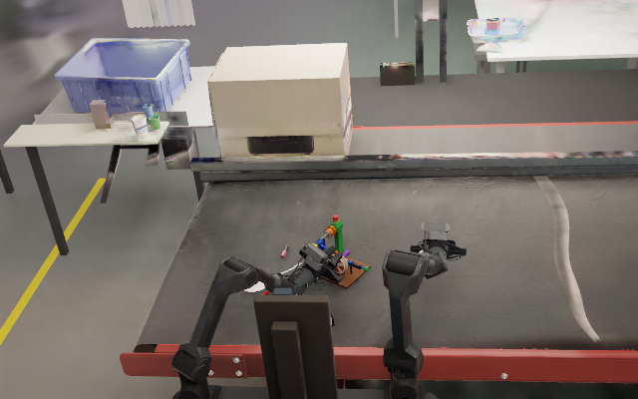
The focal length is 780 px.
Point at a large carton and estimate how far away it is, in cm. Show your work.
Location: (242, 86)
Endpoints: (210, 104), (350, 98)
Size in pixels = sqrt((350 - 210)^2 + (104 - 98)^2) = 140 px
Real size ≈ 56.2 cm
Distance from the camera = focal length * real size / size in pixels = 780 * 56.2 / 140 = 313.1 cm
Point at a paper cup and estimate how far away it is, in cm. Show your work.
Location: (139, 121)
Endpoints: (138, 114), (140, 138)
Size in pixels = sqrt((140 - 138)^2 + (138 - 114)^2) = 24 px
Real size ≈ 11.2 cm
Distance from the camera = focal length * real size / size in pixels = 780 * 11.2 / 24 = 364.0 cm
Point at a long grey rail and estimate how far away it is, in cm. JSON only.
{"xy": [278, 166], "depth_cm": 308.3}
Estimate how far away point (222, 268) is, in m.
2.151
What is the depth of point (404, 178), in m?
3.049
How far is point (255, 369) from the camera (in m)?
2.345
